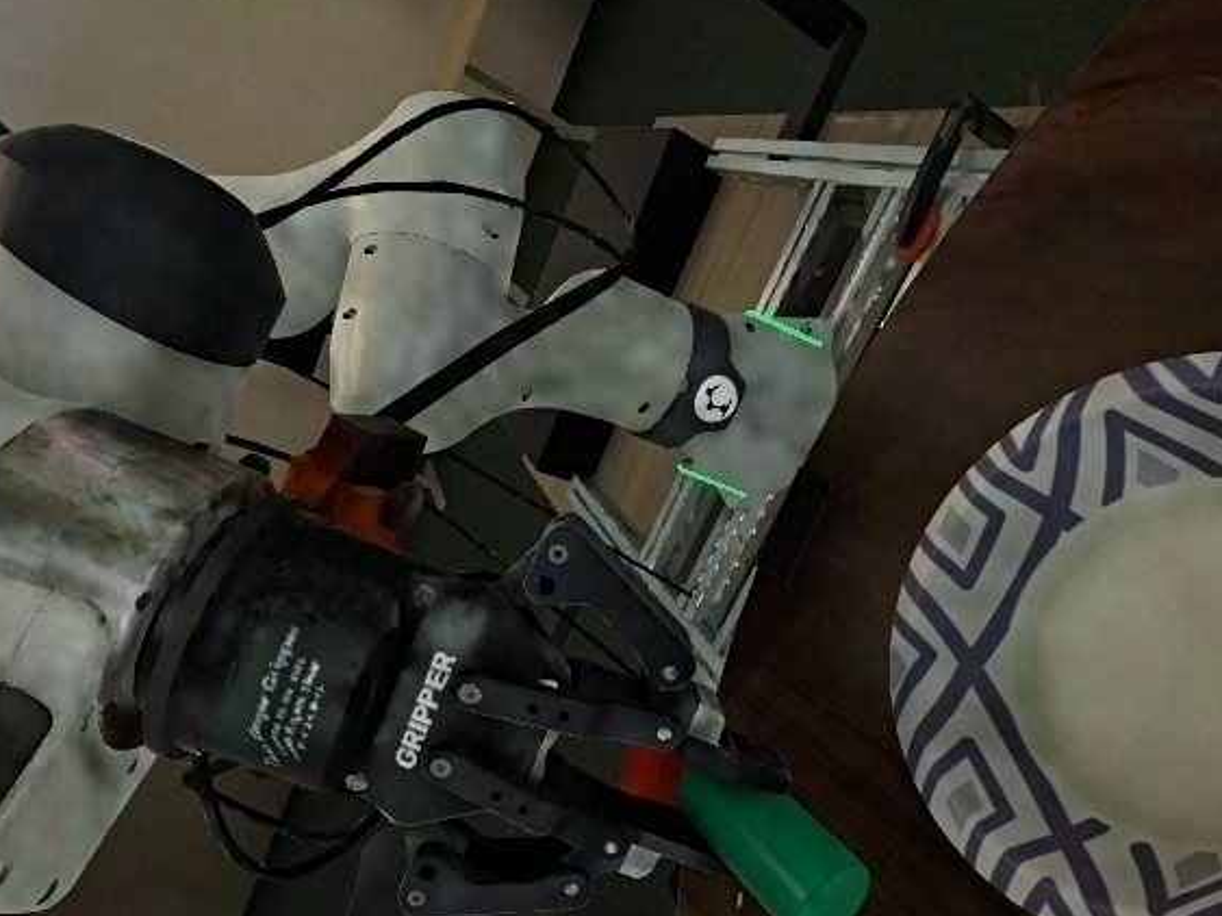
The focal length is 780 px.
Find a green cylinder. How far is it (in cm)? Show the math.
Location: (780, 875)
Edges: (736, 875), (802, 808)
Apparent size = √((802 − 736)² + (875 − 808)²) = 94 px
Real size ≈ 2.8 cm
Depth = focal length × real size ÷ apparent size = 780 × 2.8 ÷ 94 = 23.2 cm
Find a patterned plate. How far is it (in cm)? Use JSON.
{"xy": [1203, 587], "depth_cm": 21.8}
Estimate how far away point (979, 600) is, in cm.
25.8
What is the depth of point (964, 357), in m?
0.308
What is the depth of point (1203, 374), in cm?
19.8
